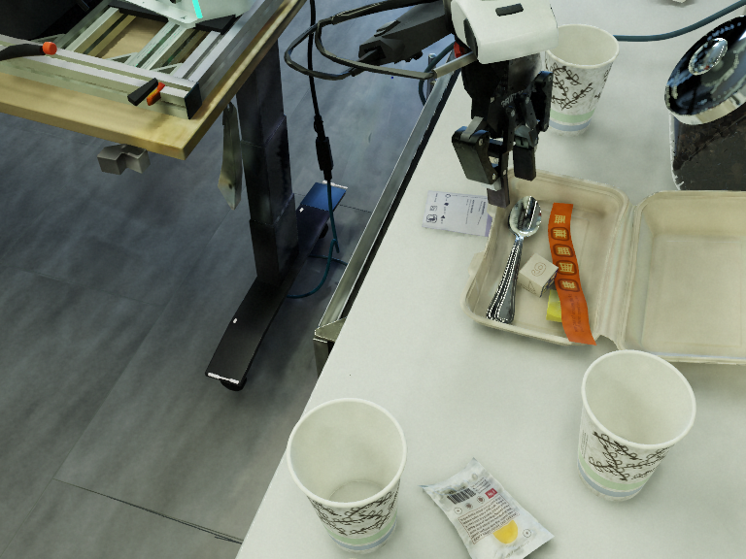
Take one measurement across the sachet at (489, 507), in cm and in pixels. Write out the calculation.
Real size: about 5.7 cm
Endpoints: (457, 532), (509, 494)
Apparent size = sqrt((509 - 457)^2 + (532 - 494)^2) = 64 px
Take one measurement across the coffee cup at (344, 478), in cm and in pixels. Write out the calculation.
Real size: about 8.2 cm
Endpoints: (309, 502), (405, 439)
Apparent size = sqrt((405 - 309)^2 + (502 - 439)^2) = 115 px
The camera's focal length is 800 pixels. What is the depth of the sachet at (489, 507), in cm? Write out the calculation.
Depth = focal length * real size / apparent size = 800 * 5.7 / 64 = 71.2 cm
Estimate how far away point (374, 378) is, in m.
0.762
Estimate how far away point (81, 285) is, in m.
1.939
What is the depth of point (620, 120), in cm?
102.6
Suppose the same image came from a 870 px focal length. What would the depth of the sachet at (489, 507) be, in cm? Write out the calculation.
Depth = focal length * real size / apparent size = 870 * 5.7 / 64 = 77.5 cm
